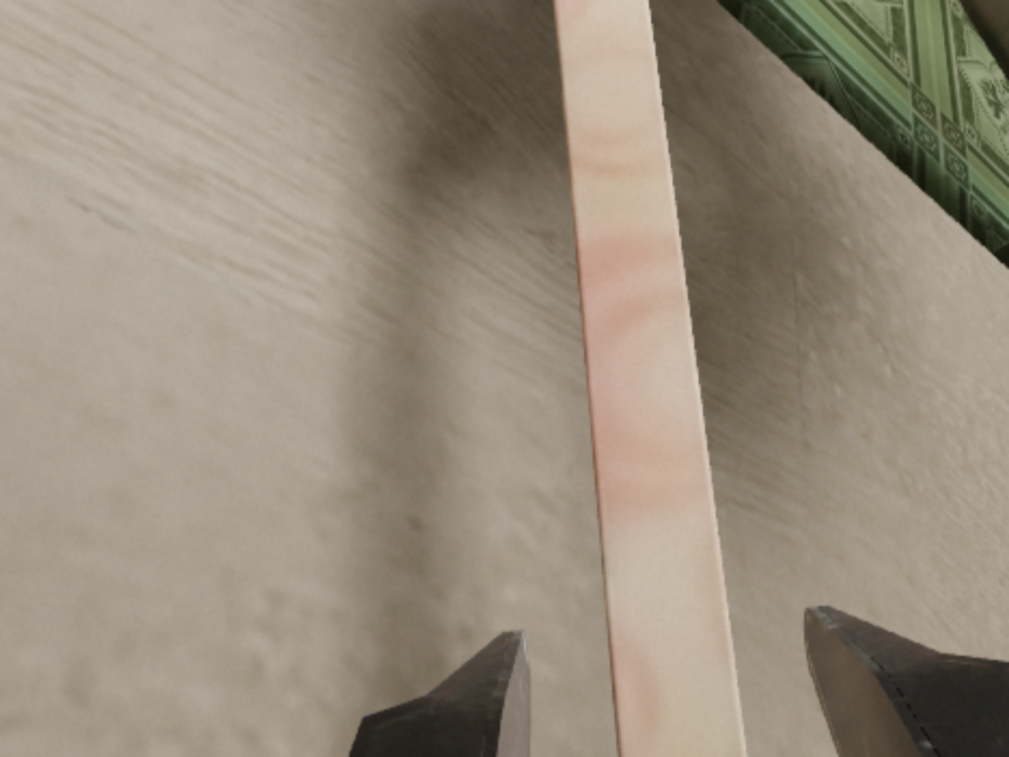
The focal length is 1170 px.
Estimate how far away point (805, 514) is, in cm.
24.5
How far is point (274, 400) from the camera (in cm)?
16.8
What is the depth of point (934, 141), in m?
1.070
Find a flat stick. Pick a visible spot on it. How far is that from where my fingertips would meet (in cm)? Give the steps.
Where the fingertips would meet: pixel (666, 641), depth ~ 13.8 cm
Flat stick: pixel (669, 725), depth ~ 13.0 cm
Forward = object depth - fingertip depth = 13.0 - 13.8 = -0.8 cm
Right of the fingertips ~ 0.0 cm
Down from the fingertips ~ 0.9 cm
Distance = sqrt(forward**2 + right**2 + down**2) = sqrt((-0.8)**2 + 0.0**2 + 0.9**2) = 1.2 cm
